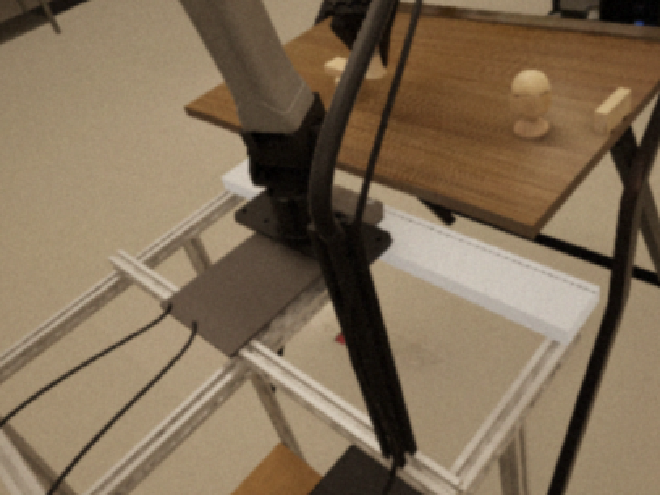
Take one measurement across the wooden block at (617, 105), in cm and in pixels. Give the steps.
True size ≈ 6.7 cm
Edge pixels: (593, 130), (632, 91)
Apparent size = √((632 − 593)² + (130 − 91)²) = 55 px
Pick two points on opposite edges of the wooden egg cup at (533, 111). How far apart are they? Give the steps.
True size ≈ 3.8 cm
Edge pixels: (512, 111), (546, 111)
Apparent size = 546 − 512 = 34 px
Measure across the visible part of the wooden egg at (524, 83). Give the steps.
True size ≈ 3.8 cm
Edge pixels: (512, 83), (547, 83)
Apparent size = 547 − 512 = 35 px
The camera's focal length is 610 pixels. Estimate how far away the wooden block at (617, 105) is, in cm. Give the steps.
Depth = focal length × true size / apparent size = 610 × 6.7 / 55 = 74.3 cm
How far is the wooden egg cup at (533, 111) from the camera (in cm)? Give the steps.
Depth = focal length × true size / apparent size = 610 × 3.8 / 34 = 68.2 cm
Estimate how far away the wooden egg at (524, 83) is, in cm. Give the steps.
Depth = focal length × true size / apparent size = 610 × 3.8 / 35 = 66.2 cm
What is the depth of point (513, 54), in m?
0.910
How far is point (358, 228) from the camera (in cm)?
33.2
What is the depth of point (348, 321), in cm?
35.0
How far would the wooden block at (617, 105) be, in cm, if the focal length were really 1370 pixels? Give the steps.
Depth = focal length × true size / apparent size = 1370 × 6.7 / 55 = 166.9 cm
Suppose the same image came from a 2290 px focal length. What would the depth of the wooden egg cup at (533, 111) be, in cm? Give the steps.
Depth = focal length × true size / apparent size = 2290 × 3.8 / 34 = 255.9 cm
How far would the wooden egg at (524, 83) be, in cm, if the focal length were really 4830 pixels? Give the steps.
Depth = focal length × true size / apparent size = 4830 × 3.8 / 35 = 524.4 cm
